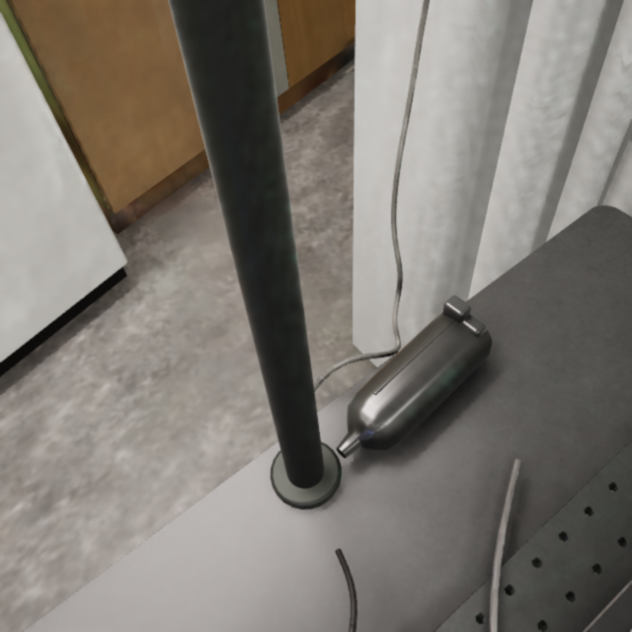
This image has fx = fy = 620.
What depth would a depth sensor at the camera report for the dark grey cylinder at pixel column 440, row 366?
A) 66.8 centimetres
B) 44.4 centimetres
B

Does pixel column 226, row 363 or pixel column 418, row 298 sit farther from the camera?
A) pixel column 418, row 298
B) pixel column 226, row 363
B

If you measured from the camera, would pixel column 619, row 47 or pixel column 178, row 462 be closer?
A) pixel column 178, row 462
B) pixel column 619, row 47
B

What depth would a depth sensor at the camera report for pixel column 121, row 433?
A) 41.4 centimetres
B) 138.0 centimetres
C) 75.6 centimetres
B

